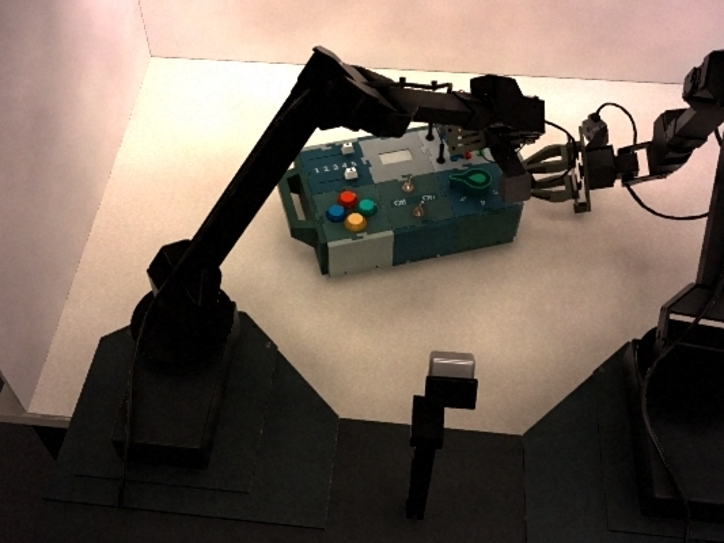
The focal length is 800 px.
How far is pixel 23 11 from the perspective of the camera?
101.1 cm

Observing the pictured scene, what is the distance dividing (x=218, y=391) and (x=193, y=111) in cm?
70.9

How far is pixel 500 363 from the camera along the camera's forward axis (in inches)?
44.91

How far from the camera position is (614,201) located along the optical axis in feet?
4.398

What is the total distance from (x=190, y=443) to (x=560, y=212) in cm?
74.1

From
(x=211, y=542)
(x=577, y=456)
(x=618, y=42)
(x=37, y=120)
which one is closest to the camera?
(x=211, y=542)

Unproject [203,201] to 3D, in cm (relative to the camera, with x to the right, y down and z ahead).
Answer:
(-26.7, -11.7, 133.3)

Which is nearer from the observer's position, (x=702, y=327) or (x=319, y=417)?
(x=702, y=327)

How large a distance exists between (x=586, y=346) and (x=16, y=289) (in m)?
0.789

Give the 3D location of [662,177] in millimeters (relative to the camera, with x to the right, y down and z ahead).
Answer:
(457, -144, 1225)

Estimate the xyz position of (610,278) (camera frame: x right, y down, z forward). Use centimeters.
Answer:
(38.3, 1.2, 123.8)

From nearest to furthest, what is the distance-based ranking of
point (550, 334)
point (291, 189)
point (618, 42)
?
point (550, 334), point (291, 189), point (618, 42)

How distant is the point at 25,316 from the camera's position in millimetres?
1061

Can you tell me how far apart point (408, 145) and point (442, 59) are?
1.026 feet

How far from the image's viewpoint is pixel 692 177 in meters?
1.378

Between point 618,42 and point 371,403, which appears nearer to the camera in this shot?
point 371,403

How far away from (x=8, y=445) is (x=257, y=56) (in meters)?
1.081

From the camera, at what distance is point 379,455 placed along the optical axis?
3.101 feet

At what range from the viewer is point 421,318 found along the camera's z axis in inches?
46.77

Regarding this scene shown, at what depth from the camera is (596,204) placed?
1.336 metres

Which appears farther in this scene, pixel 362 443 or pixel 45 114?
pixel 45 114

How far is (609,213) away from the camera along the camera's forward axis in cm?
132.3

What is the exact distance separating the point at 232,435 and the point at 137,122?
0.738 m
